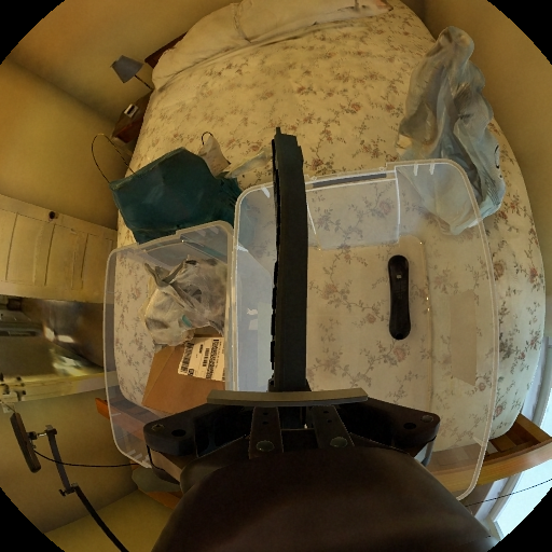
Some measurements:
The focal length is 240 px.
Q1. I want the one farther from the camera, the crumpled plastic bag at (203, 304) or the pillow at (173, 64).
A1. The pillow

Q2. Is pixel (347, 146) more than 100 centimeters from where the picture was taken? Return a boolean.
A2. False

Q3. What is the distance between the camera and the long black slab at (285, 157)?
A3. 18.5 centimeters

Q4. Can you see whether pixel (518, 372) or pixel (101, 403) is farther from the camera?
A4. Pixel (101, 403)

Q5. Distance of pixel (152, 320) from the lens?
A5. 47.6 centimeters

